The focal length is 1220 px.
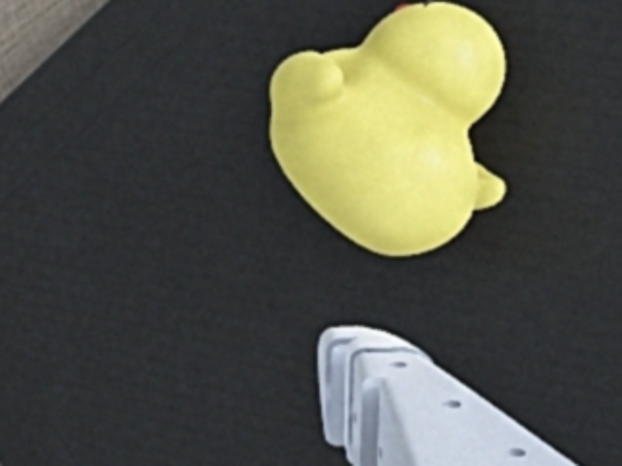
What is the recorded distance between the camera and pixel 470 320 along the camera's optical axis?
0.562ft

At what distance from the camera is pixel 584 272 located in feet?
0.54

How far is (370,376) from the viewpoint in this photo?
0.12 metres

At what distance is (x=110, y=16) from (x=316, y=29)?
3.4cm

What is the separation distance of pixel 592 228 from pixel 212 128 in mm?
57

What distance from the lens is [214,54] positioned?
7.13 inches

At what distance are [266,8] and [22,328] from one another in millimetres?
66

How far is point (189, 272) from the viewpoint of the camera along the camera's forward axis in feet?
0.61

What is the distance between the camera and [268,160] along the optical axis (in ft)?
0.59

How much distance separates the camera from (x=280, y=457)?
18.3 centimetres

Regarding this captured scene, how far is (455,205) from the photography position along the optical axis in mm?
145

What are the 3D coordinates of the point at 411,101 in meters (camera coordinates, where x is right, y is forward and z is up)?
(0.012, 0.148, 0.016)

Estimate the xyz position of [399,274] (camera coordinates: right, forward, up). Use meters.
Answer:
(0.012, 0.174, -0.006)
